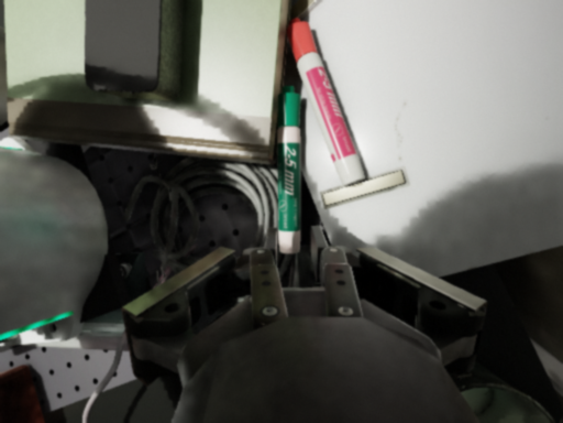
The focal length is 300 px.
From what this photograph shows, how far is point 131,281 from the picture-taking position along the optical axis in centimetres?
27.7

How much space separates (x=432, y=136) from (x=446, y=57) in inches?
1.87

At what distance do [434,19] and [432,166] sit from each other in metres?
0.091

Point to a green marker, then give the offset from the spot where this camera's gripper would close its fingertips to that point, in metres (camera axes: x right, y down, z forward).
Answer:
[286,238], offset (-0.005, -0.001, 0.022)

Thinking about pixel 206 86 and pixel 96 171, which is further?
pixel 96 171

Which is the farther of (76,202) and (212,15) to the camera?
(76,202)

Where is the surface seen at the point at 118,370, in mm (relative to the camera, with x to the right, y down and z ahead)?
(-163, 159, 304)

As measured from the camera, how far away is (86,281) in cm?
24.8

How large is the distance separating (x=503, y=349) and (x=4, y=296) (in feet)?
1.161

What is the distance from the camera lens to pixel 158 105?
0.220 m

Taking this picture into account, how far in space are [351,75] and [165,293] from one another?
18.4 centimetres

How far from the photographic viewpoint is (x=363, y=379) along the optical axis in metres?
0.054

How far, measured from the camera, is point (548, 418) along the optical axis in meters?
0.170

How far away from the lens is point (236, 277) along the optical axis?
151 mm

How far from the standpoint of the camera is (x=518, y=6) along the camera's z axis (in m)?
0.172

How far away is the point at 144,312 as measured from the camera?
11.0 centimetres

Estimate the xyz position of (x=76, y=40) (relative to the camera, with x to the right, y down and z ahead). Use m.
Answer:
(-0.151, -0.126, 0.225)

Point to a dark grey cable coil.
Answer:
(188,167)

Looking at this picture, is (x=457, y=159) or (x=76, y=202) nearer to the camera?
(x=457, y=159)
